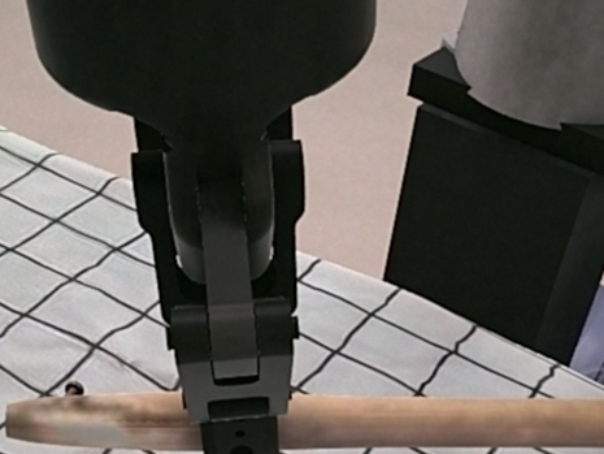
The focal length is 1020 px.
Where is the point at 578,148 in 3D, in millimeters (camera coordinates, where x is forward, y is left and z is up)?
(725, -191, 53)

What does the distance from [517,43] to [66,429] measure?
517mm

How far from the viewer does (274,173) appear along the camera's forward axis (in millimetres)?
233

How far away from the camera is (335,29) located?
204mm

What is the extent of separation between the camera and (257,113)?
0.667 ft

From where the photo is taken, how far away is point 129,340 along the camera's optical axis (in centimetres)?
51.4

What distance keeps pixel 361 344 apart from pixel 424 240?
302mm

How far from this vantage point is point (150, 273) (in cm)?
56.8

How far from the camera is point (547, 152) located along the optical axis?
740 mm

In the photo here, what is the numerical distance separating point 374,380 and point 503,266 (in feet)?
1.00

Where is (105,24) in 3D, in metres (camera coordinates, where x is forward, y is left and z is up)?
(0.193, 0.037, 0.037)

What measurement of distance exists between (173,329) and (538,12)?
0.56 m

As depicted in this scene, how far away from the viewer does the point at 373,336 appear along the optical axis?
541 millimetres

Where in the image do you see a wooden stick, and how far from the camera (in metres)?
[469, 424], 0.310 metres

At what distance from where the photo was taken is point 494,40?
0.74 m
